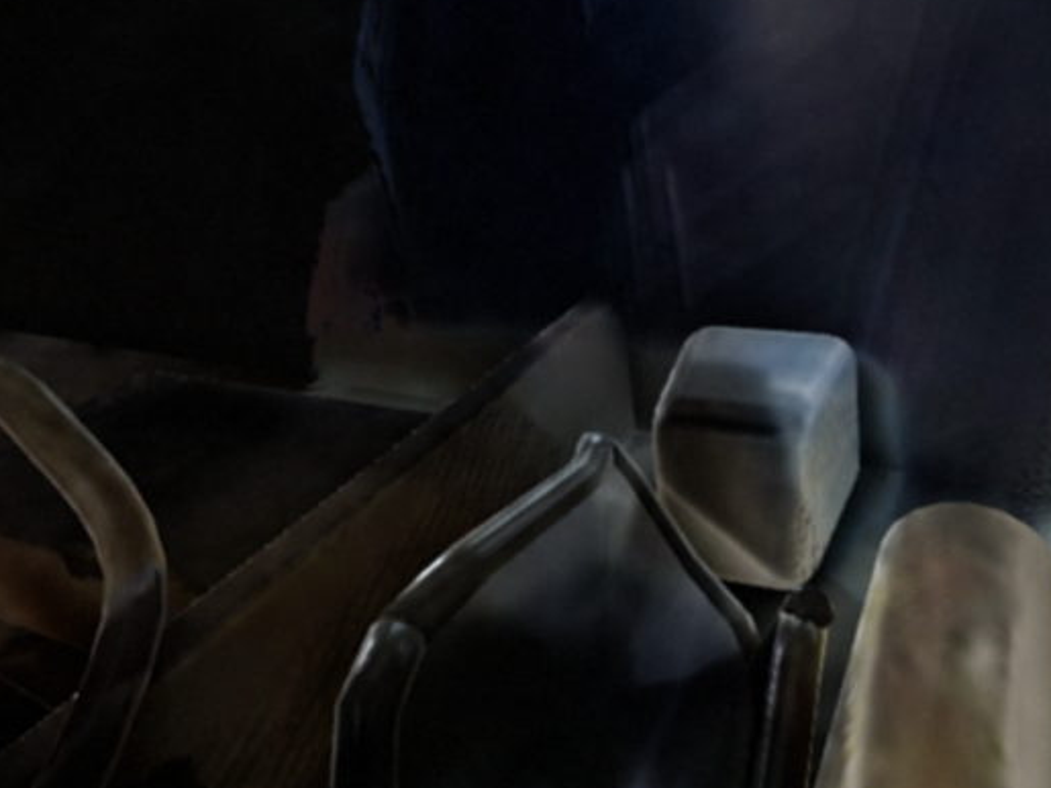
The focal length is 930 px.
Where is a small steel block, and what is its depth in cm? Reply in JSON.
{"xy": [725, 470], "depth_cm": 9.0}
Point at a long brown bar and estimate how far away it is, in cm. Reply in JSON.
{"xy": [960, 678], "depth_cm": 6.2}
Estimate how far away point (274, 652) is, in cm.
7.2
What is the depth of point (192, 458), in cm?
10.6
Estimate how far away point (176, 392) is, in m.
0.12
